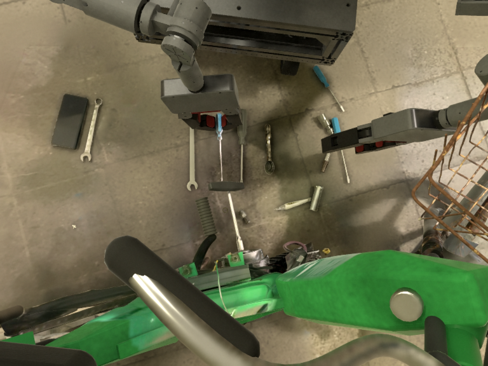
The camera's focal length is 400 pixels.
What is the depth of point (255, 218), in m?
1.216
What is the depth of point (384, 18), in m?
1.307
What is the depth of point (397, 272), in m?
0.528
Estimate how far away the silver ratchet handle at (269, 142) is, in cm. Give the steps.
Actual size ≈ 15.5 cm
Endpoints: (269, 125), (269, 174)
Size in pixels = 174 - 125 = 49 px
Depth = focal length · actual size / size in pixels = 400 · 15.5 / 49 = 126.5 cm
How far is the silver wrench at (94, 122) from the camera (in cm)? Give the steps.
Actual size ≈ 18.4 cm
Endpoints: (86, 156), (101, 98)
Size in pixels = √((101 - 86)² + (156 - 98)²) = 60 px
Depth = focal length · actual size / size in pixels = 400 · 18.4 / 60 = 122.7 cm
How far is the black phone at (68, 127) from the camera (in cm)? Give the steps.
Actual size ≈ 16.7 cm
Endpoints: (63, 148), (76, 95)
Size in pixels = √((76 - 63)² + (148 - 95)²) = 55 px
Depth = focal length · actual size / size in pixels = 400 · 16.7 / 55 = 121.5 cm
